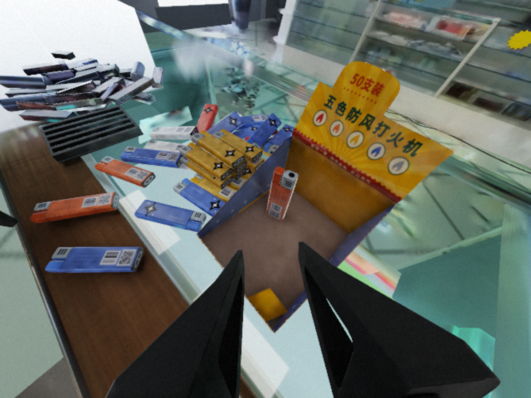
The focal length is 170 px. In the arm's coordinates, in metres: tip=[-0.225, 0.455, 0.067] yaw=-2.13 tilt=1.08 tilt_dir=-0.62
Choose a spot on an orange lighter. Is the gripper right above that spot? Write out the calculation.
Orange lighter: pixel (276, 211)
Going straight down, the gripper lands at: (261, 281)
Gap right in the image: about 0.024 m
Gap up in the image: about 0.078 m
Image right, in the arm's axes = (cos(yaw), sin(yaw)) = (cos(-2.13), sin(-2.13)) = (-0.531, -0.848)
Image up, in the arm's axes = (-sin(yaw), cos(yaw)) = (0.848, -0.531)
Move = gap right * image right + gap up * image up = 0.024 * (-0.531, -0.848) + 0.078 * (0.848, -0.531) = (0.053, -0.062) m
Goal = tip + move = (-0.225, 0.455) + (0.053, -0.062) = (-0.172, 0.393) m
Distance to move = sqrt(0.053^2 + (-0.062)^2) = 0.082 m
Lined up (within 0.02 m)? 0.082 >= 0.02, so no
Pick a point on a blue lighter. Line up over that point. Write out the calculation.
Blue lighter: pixel (150, 213)
Going straight down, the gripper lands at: (261, 281)
Gap right in the image: about -0.131 m
Gap up in the image: about 0.085 m
Image right, in the arm's axes = (cos(yaw), sin(yaw)) = (cos(-2.13), sin(-2.13)) = (-0.531, -0.848)
Image up, in the arm's axes = (-sin(yaw), cos(yaw)) = (0.848, -0.531)
Move = gap right * image right + gap up * image up = -0.131 * (-0.531, -0.848) + 0.085 * (0.848, -0.531) = (0.142, 0.066) m
Goal = tip + move = (-0.225, 0.455) + (0.142, 0.066) = (-0.083, 0.521) m
Distance to move = sqrt(0.142^2 + 0.066^2) = 0.157 m
Lined up to begin with (within 0.02 m)? 0.157 >= 0.02, so no
